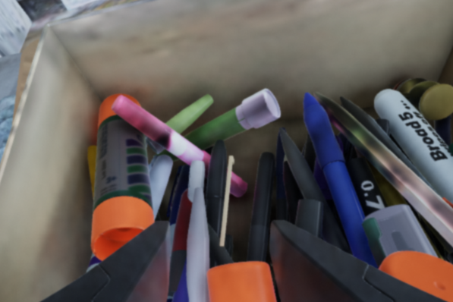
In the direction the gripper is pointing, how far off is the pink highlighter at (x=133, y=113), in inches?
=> approx. 3.0 in
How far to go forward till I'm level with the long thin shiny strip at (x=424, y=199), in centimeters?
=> approx. 2.3 cm
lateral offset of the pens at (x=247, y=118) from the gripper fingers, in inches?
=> 0.8 in right
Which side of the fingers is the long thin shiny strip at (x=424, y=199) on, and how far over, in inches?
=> 2.9 in right
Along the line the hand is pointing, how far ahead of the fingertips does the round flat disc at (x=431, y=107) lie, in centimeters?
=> approx. 7.6 cm
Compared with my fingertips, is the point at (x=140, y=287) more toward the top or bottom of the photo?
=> bottom
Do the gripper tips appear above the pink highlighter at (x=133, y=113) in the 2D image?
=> no
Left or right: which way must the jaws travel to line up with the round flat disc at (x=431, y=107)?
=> right
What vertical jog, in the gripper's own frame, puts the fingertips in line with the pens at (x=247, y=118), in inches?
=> 0.8 in up
